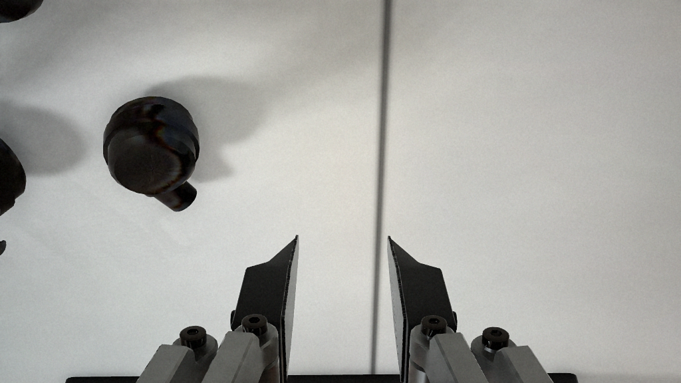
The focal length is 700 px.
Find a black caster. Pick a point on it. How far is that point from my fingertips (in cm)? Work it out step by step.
Where the fingertips would meet: pixel (343, 242), depth ≈ 21.8 cm
Black caster: pixel (141, 146), depth ≈ 29.1 cm
Forward = object depth − fingertip depth = 29.1 − 21.8 = 7.3 cm
Right of the fingertips ≈ -8.4 cm
Down from the fingertips ≈ -3.4 cm
Total distance = √(forward² + right² + down²) = √(7.3² + (-8.4)² + (-3.4)²) = 11.6 cm
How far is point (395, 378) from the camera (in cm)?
48.6
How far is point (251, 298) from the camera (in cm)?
16.8
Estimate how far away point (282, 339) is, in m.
0.165
